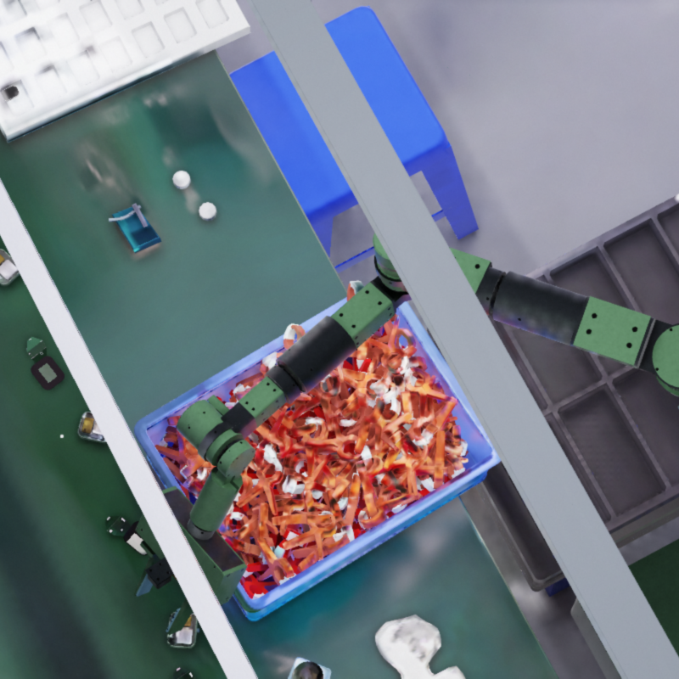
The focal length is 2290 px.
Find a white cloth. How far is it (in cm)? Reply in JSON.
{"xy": [415, 643], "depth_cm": 318.7}
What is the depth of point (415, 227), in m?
2.10
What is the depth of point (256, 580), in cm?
315.7
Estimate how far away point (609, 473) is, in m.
3.44
